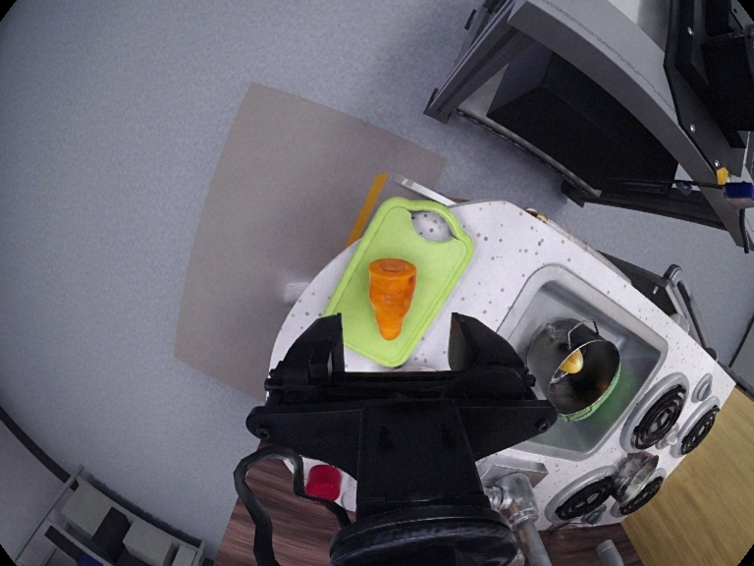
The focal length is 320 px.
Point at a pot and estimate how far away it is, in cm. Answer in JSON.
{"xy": [597, 353], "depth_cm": 30.8}
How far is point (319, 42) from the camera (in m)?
0.630
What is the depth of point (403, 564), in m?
0.038
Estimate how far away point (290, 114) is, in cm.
68.9
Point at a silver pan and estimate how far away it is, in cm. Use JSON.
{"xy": [629, 473], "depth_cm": 29.3}
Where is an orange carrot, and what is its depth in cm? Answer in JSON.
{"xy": [387, 289], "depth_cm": 19.7}
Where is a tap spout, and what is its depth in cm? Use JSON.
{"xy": [529, 541], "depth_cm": 21.1}
